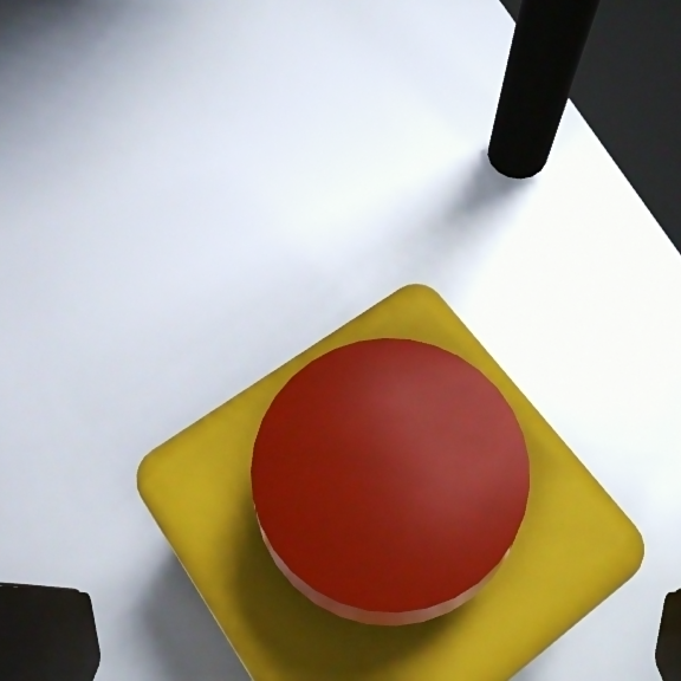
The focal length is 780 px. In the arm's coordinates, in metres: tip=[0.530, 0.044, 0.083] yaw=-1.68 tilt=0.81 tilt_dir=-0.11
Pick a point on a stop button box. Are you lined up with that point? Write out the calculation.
Stop button box: at (471, 498)
Going straight down, the gripper lands at: (376, 634)
Error right in the picture ≈ 0.013 m
Error up in the picture ≈ 0.017 m
Picture right, in the arm's axes = (cos(yaw), sin(yaw)) = (cos(-1.68), sin(-1.68)) = (-0.109, -0.994)
Picture up, in the arm's axes = (-sin(yaw), cos(yaw)) = (0.994, -0.109)
Move = error right × picture right + error up × picture up = 0.013 × (-0.109, -0.994) + 0.017 × (0.994, -0.109) = (0.015, -0.015) m
Goal = tip + move = (0.530, 0.044) + (0.015, -0.015) = (0.545, 0.029) m
Distance to move = √(0.015² + (-0.015)²) = 0.021 m
Lined up (within 0.02 m)? 0.021 ≥ 0.02, so no
